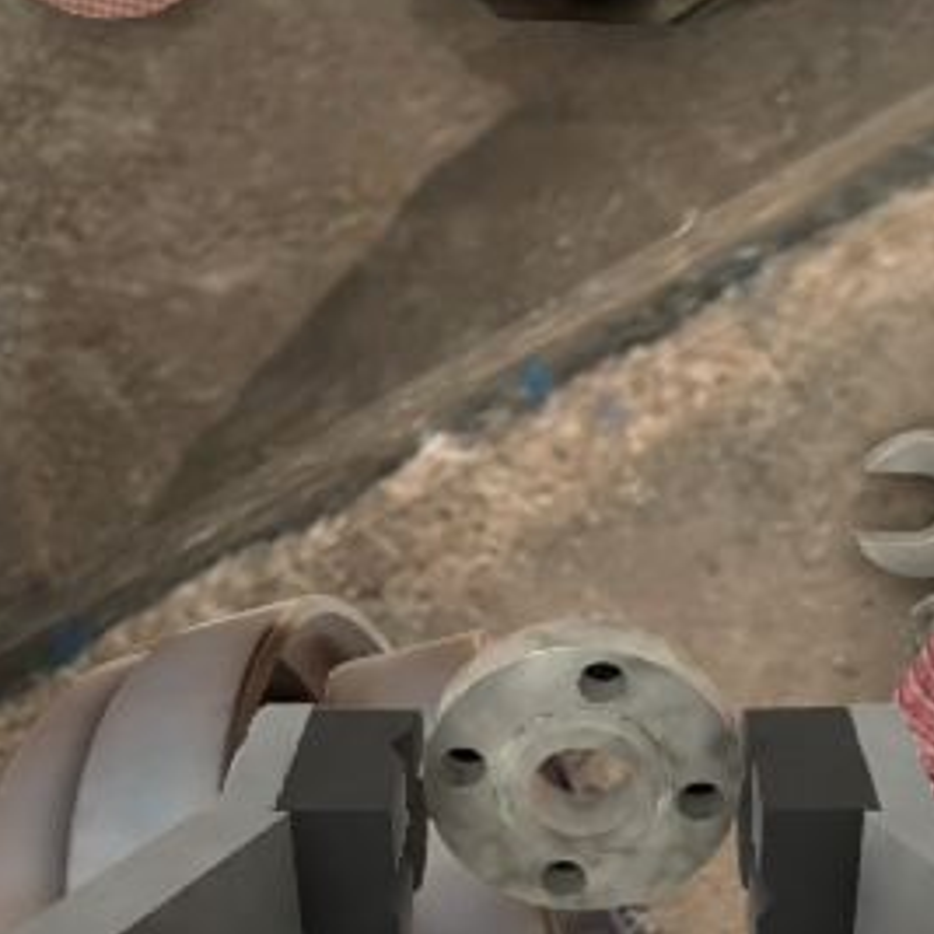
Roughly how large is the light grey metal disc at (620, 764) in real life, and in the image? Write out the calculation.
Physical span ≈ 2.9 cm
Edges: (424, 764), (740, 764)
Apparent span = 740 − 424 = 316 px
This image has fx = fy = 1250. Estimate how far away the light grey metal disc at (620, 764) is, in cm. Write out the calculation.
Distance = focal length × physical span / apparent span = 1250 × 2.9 / 316 = 11.5 cm
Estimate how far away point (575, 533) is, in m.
0.29
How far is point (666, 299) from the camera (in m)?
0.28
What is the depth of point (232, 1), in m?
0.29
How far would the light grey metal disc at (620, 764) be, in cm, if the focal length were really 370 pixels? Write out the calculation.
Distance = focal length × physical span / apparent span = 370 × 2.9 / 316 = 3.4 cm
